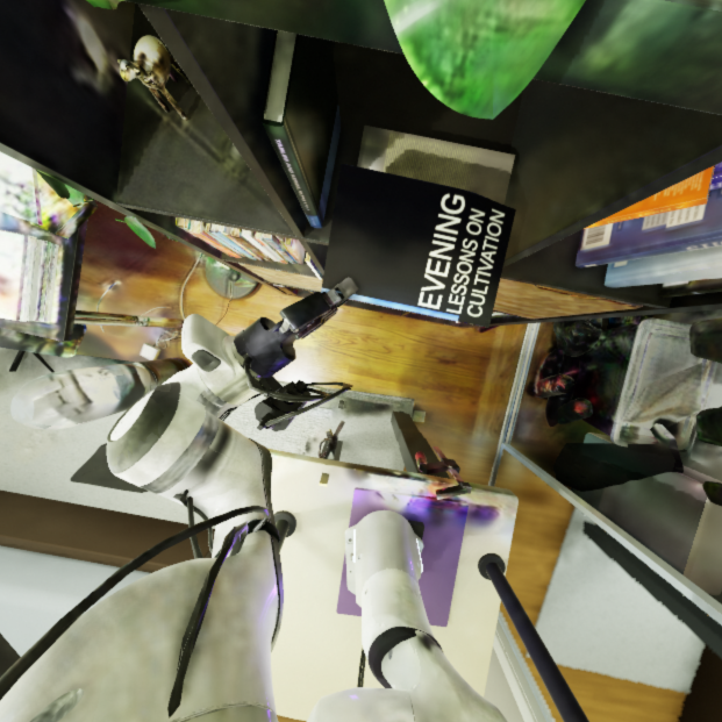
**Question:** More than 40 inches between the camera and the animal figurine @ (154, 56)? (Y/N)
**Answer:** N

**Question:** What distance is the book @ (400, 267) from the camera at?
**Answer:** 13.4 inches

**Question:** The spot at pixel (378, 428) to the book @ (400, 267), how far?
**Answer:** 54.8 inches

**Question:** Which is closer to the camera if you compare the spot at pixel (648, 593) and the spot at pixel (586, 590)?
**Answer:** The spot at pixel (648, 593)

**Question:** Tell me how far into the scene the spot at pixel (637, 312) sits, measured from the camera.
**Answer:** 21.3 inches

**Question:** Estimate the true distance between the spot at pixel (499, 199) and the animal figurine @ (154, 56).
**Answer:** 21.9 inches

